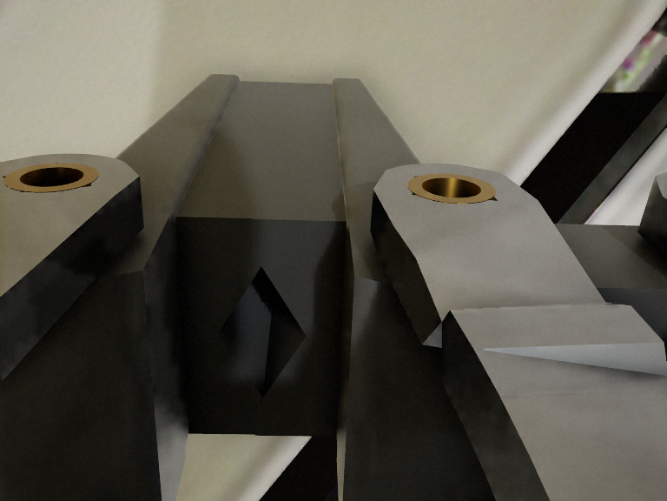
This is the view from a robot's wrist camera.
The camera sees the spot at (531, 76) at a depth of 0.111 m.
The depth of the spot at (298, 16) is 0.122 m.
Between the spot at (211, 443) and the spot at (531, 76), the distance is 0.078 m.
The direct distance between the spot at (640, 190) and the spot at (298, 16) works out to 0.066 m.
